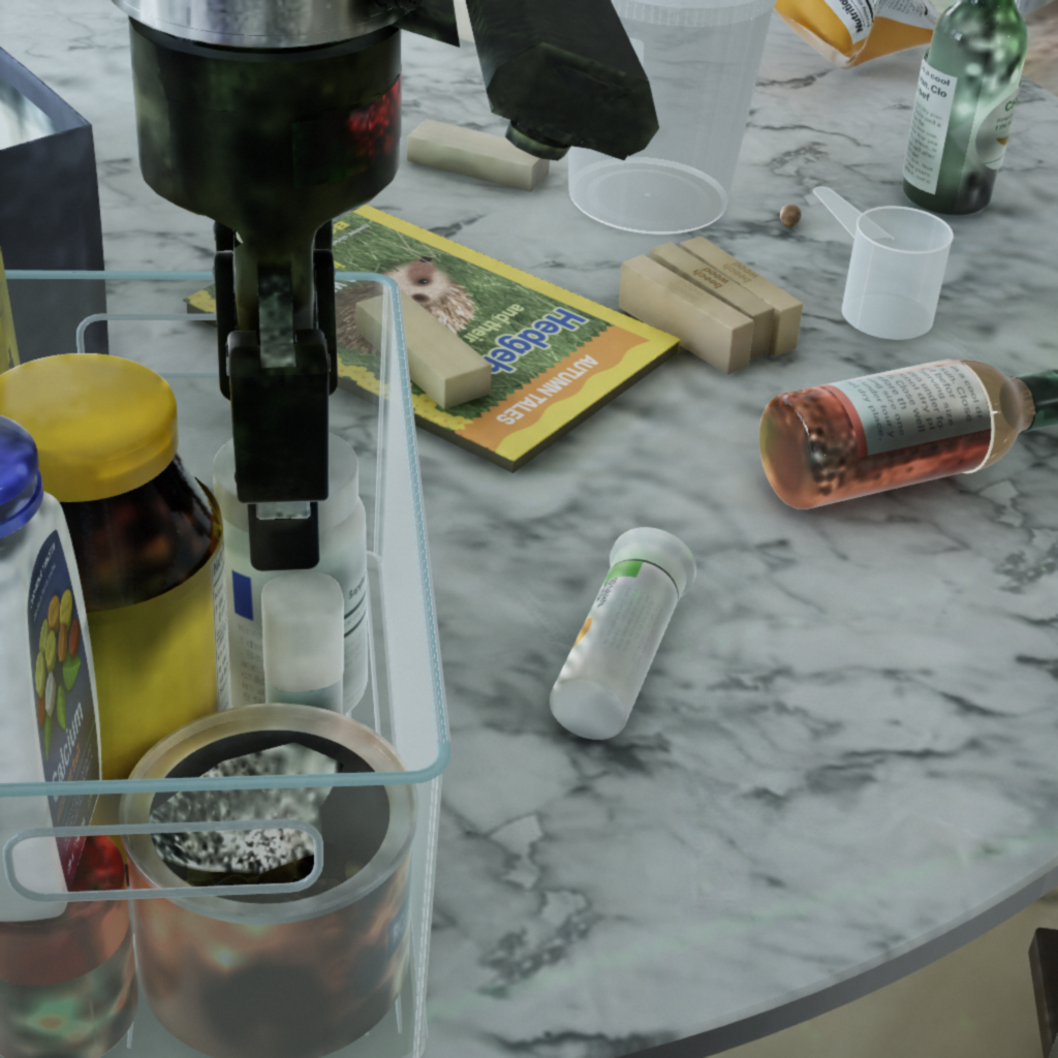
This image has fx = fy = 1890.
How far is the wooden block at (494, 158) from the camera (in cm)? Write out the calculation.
Physical size ≈ 7.9 cm
Edge pixels: (407, 137), (548, 172)
Apparent size = √((548 - 407)² + (172 - 137)²) = 145 px
Distance from the camera = focal length · physical size / apparent size = 1890 · 7.9 / 145 = 103.0 cm
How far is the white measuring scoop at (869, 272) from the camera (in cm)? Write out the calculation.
Physical size ≈ 6.1 cm
Edge pixels: (856, 328), (885, 206)
Apparent size = √((885 - 856)² + (328 - 206)²) = 125 px
Distance from the camera = focal length · physical size / apparent size = 1890 · 6.1 / 125 = 92.2 cm
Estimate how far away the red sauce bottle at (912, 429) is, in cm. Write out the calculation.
Physical size ≈ 4.8 cm
Edge pixels: (899, 368), (923, 481)
Apparent size = √((923 - 899)² + (481 - 368)²) = 116 px
Distance from the camera = focal length · physical size / apparent size = 1890 · 4.8 / 116 = 78.2 cm
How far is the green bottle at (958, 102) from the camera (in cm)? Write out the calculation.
Physical size ≈ 5.2 cm
Edge pixels: (915, 95), (1013, 113)
Apparent size = √((1013 - 915)² + (113 - 95)²) = 100 px
Distance from the camera = focal length · physical size / apparent size = 1890 · 5.2 / 100 = 98.3 cm
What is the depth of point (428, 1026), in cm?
57.2
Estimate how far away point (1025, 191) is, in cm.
104.7
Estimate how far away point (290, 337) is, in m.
0.516
